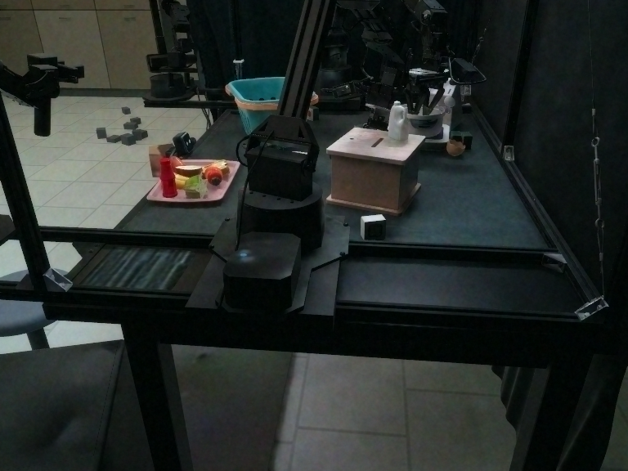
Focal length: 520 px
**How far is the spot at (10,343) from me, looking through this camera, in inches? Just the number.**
71.1

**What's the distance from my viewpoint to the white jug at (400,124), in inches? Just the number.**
37.9

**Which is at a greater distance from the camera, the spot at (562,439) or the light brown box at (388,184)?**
light brown box at (388,184)

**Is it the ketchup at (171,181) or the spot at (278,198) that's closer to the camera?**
spot at (278,198)

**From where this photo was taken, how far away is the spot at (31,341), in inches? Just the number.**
51.1

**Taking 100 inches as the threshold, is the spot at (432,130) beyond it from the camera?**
No

